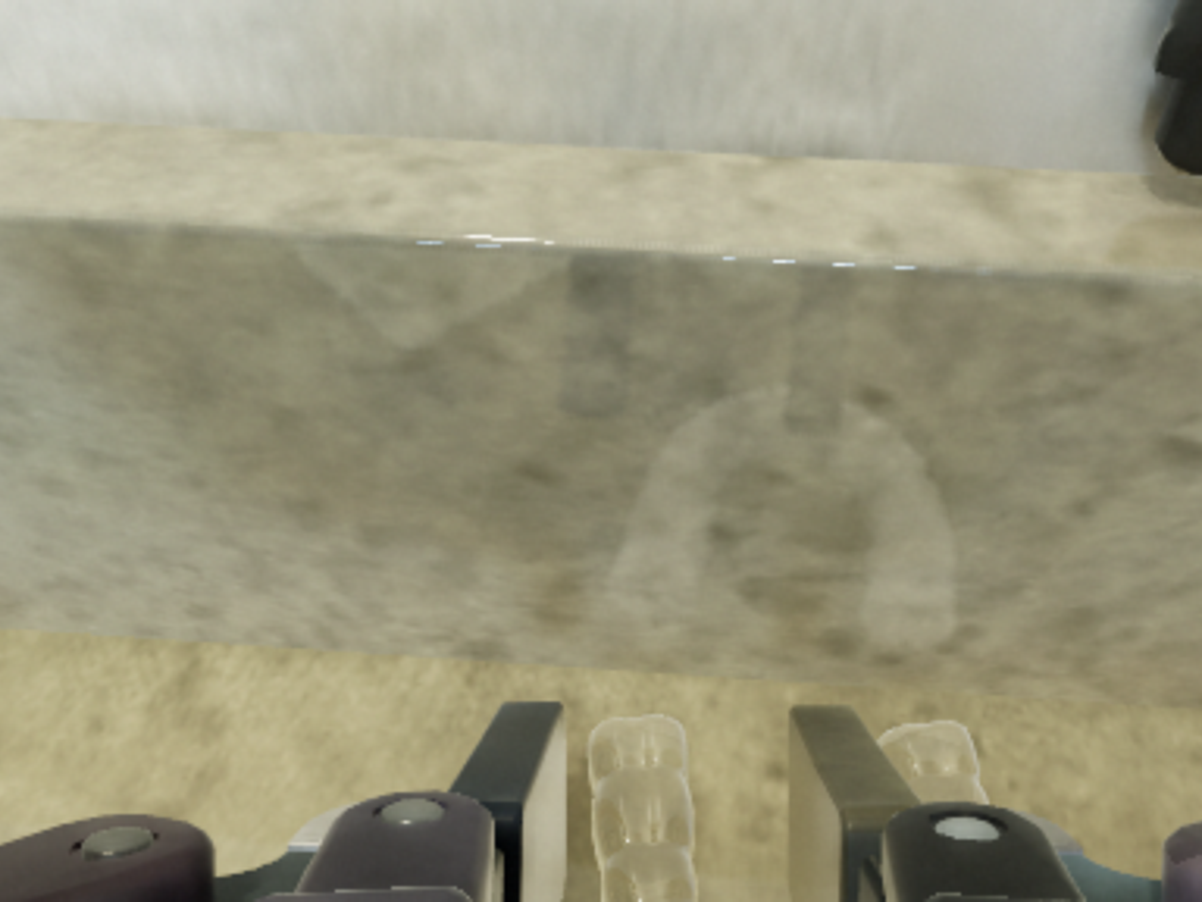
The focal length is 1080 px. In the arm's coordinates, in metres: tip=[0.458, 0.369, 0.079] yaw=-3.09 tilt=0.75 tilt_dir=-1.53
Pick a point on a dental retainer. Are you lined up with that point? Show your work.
Dental retainer: pixel (630, 772)
Where the gripper would land if lowered vertically: (676, 848)
Gap right in the image ≈ -0.005 m
Gap up in the image ≈ 0.010 m
Image right, in the arm's axes = (cos(yaw), sin(yaw)) = (cos(-3.09), sin(-3.09)) = (-0.999, -0.052)
Image up, in the arm's axes = (-sin(yaw), cos(yaw)) = (0.052, -0.999)
Move = gap right * image right + gap up * image up = -0.005 * (-0.999, -0.052) + 0.010 * (0.052, -0.999) = (0.006, -0.010) m
Target = tip + move = (0.458, 0.369) + (0.006, -0.010) = (0.464, 0.359) m
Length of the move = sqrt(0.006^2 + (-0.010)^2) = 0.012 m
Lined up (within 0.02 m)? 0.012 < 0.02, so yes
